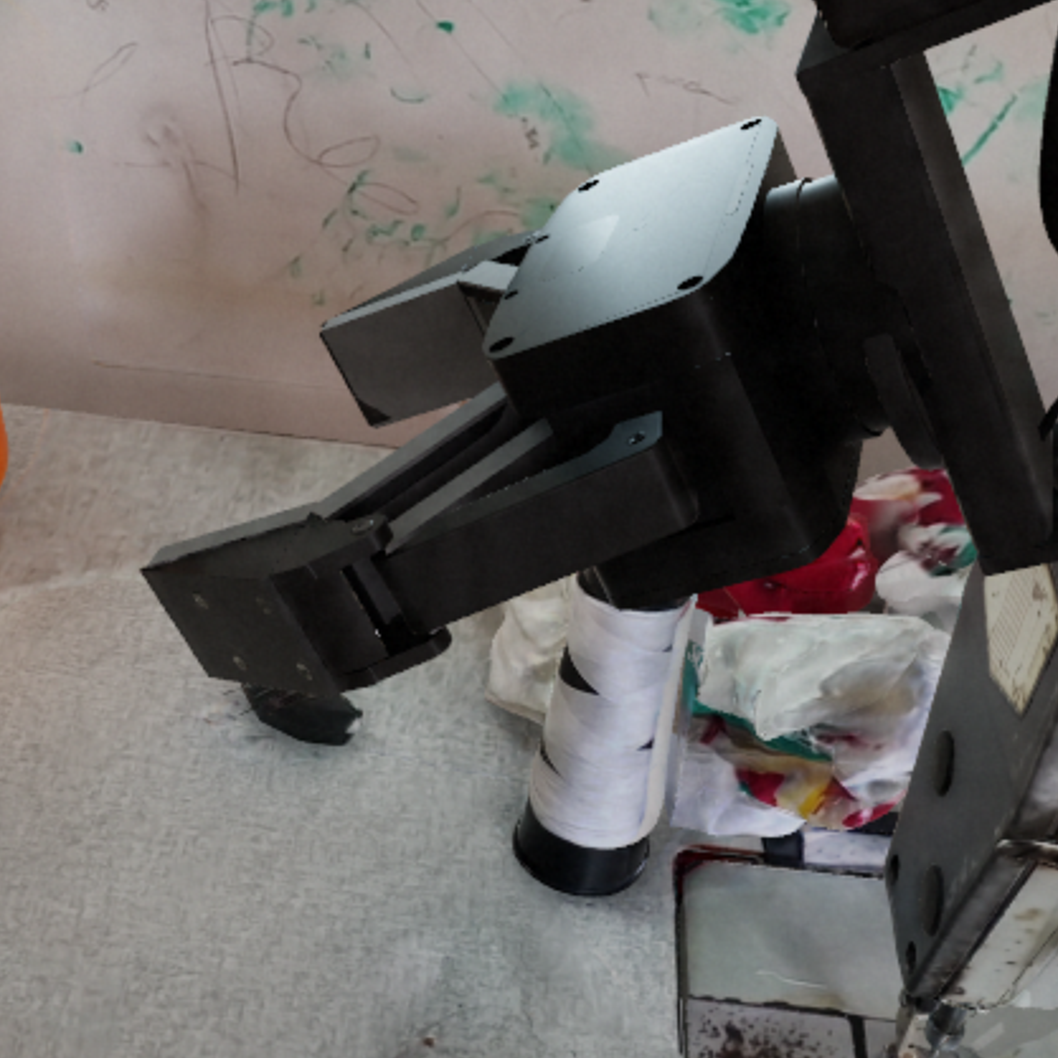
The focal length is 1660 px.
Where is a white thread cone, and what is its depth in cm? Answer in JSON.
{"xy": [638, 673], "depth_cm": 51.2}
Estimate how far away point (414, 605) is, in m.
0.278
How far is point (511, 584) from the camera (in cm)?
27.5
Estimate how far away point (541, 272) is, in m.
0.298
